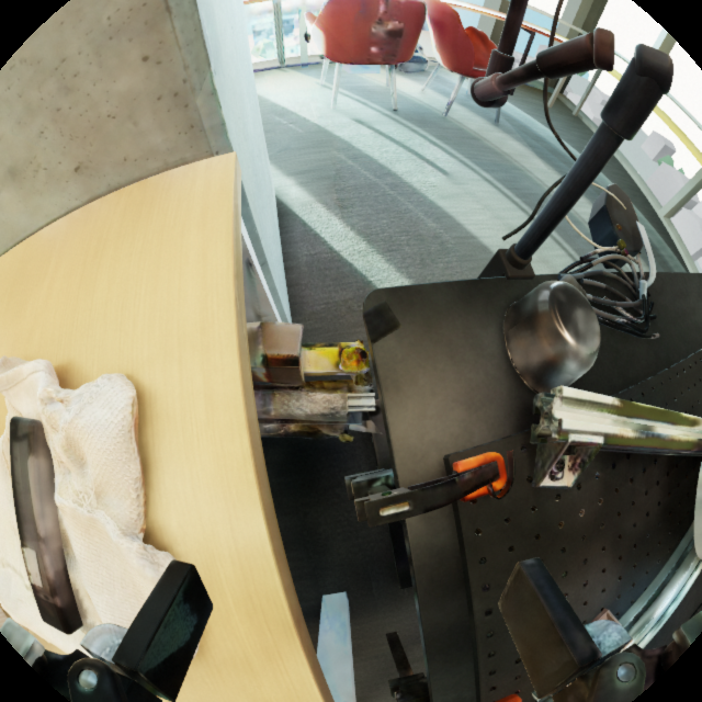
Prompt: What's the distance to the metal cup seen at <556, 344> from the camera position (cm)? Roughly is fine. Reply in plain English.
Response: From the lens, the metal cup seen at <556, 344> is about 19 centimeters away.

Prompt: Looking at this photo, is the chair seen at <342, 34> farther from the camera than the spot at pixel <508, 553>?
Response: yes

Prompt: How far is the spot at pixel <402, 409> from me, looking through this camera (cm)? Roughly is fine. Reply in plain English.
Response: Relative to the camera, the spot at pixel <402, 409> sits at a depth of 22 centimeters.

